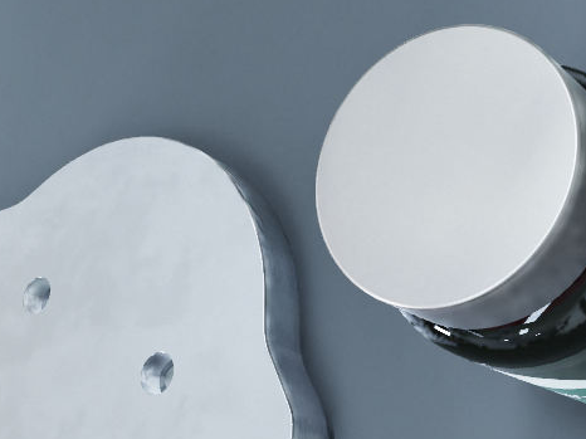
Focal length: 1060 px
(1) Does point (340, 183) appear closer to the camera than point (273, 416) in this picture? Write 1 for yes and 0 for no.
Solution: 1
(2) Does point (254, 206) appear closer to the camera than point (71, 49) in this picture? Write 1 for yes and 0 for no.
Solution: 1
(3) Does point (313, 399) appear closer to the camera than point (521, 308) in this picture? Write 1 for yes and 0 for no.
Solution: 0
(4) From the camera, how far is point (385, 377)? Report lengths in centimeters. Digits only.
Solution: 32.3
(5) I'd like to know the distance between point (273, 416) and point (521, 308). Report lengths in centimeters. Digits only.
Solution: 14.2
